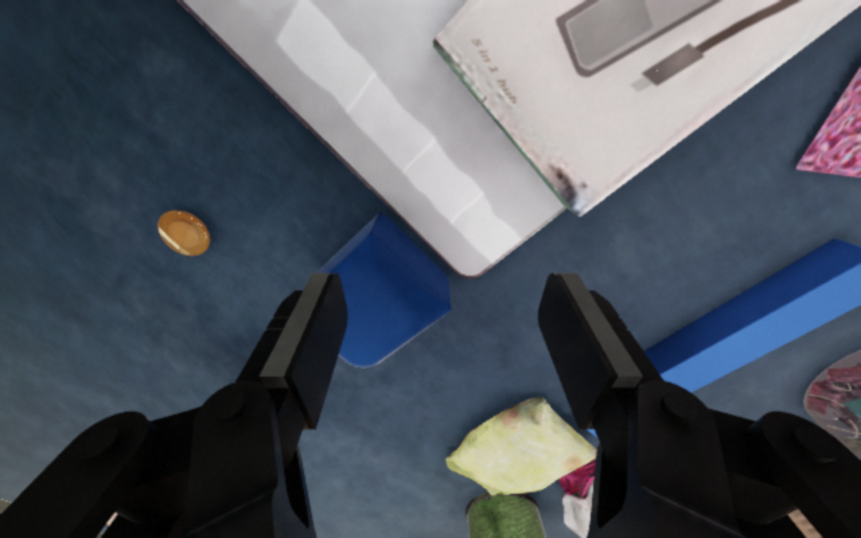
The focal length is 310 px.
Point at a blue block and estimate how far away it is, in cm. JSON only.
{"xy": [402, 304], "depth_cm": 15.3}
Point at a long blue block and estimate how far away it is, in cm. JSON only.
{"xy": [805, 303], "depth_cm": 19.2}
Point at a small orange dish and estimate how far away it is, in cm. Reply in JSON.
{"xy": [179, 237], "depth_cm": 18.8}
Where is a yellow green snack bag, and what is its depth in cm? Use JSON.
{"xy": [532, 435], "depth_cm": 23.8}
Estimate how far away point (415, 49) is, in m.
0.147
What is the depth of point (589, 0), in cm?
12.1
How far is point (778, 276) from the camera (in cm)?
20.5
